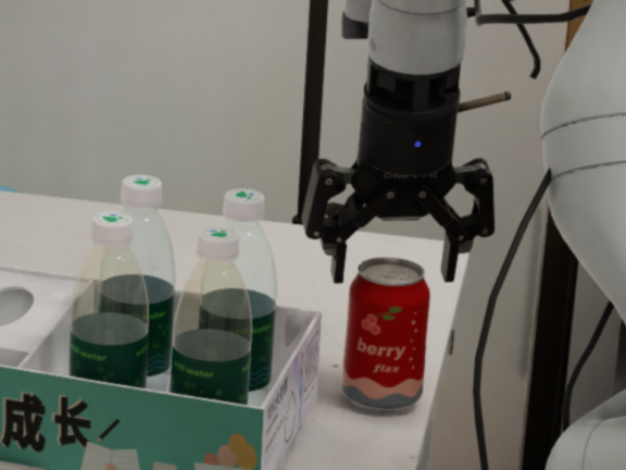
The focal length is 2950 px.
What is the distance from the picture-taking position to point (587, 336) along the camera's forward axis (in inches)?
125.54

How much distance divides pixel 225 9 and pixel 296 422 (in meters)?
0.865

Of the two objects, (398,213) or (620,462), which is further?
(398,213)

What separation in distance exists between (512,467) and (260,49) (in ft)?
1.807

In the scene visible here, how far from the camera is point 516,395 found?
3.238m

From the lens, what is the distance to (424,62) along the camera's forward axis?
2.249 meters

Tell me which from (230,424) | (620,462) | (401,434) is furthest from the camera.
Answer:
(401,434)

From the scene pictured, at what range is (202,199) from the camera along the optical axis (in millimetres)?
3198

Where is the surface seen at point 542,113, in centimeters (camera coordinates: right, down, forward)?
(14.4, -7.6, 184.9)

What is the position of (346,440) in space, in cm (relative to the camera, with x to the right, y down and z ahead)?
(2.6, 16.4, 235.4)

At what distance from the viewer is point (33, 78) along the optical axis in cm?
317.0

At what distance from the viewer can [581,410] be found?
3.221 metres

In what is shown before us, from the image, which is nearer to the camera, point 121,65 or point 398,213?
point 398,213

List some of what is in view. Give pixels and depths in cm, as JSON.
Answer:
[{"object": "water bottle", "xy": [117, 279], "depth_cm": 224.2}, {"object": "red drink can", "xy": [397, 336], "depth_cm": 237.0}]

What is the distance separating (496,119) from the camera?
312.4cm

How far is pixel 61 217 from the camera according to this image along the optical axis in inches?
108.44

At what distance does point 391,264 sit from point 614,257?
619 mm

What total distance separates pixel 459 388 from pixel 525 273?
15.6 centimetres
